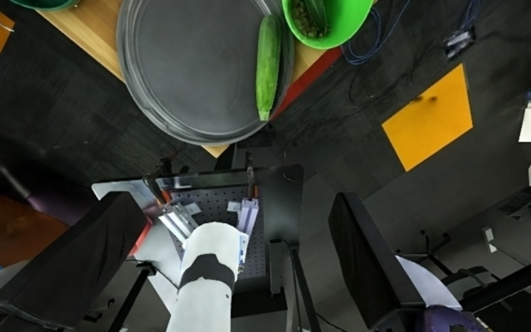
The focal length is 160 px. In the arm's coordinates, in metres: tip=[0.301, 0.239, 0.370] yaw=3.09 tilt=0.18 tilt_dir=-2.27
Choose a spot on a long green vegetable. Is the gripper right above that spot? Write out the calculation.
Long green vegetable: at (265, 95)
Going straight down, the gripper lands at: (244, 108)
Gap right in the picture ≈ 0.048 m
Gap up in the picture ≈ 0.029 m
Picture right, in the arm's axes = (cos(yaw), sin(yaw)) = (cos(3.09), sin(3.09)) = (-0.999, 0.052)
Picture up, in the arm's axes = (-sin(yaw), cos(yaw)) = (-0.052, -0.999)
Move = gap right × picture right + gap up × picture up = 0.048 × (-0.999, 0.052) + 0.029 × (-0.052, -0.999) = (-0.049, -0.026) m
Target = tip + move = (0.301, 0.239) + (-0.049, -0.026) = (0.252, 0.213) m
Length of the move = √((-0.049)² + (-0.026)²) = 0.055 m
Lined up (within 0.02 m)? 0.055 ≥ 0.02, so no
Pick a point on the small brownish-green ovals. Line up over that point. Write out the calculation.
Small brownish-green ovals: at (297, 12)
Going straight down, the gripper lands at: (244, 108)
Gap right in the picture ≈ 0.110 m
Gap up in the picture ≈ 0.175 m
Picture right, in the arm's axes = (cos(yaw), sin(yaw)) = (cos(3.09), sin(3.09)) = (-0.999, 0.052)
Picture up, in the arm's axes = (-sin(yaw), cos(yaw)) = (-0.052, -0.999)
Move = gap right × picture right + gap up × picture up = 0.110 × (-0.999, 0.052) + 0.175 × (-0.052, -0.999) = (-0.119, -0.169) m
Target = tip + move = (0.301, 0.239) + (-0.119, -0.169) = (0.182, 0.070) m
Length of the move = √((-0.119)² + (-0.169)²) = 0.207 m
Lined up before the move (within 0.02 m)? 0.207 ≥ 0.02, so no
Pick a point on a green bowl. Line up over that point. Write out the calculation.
Green bowl: at (338, 11)
Going straight down, the gripper lands at: (244, 108)
Gap right in the picture ≈ 0.196 m
Gap up in the picture ≈ 0.181 m
Picture right, in the arm's axes = (cos(yaw), sin(yaw)) = (cos(3.09), sin(3.09)) = (-0.999, 0.052)
Picture up, in the arm's axes = (-sin(yaw), cos(yaw)) = (-0.052, -0.999)
Move = gap right × picture right + gap up × picture up = 0.196 × (-0.999, 0.052) + 0.181 × (-0.052, -0.999) = (-0.205, -0.171) m
Target = tip + move = (0.301, 0.239) + (-0.205, -0.171) = (0.096, 0.068) m
Length of the move = √((-0.205)² + (-0.171)²) = 0.267 m
Lined up before the move (within 0.02 m)? 0.267 ≥ 0.02, so no
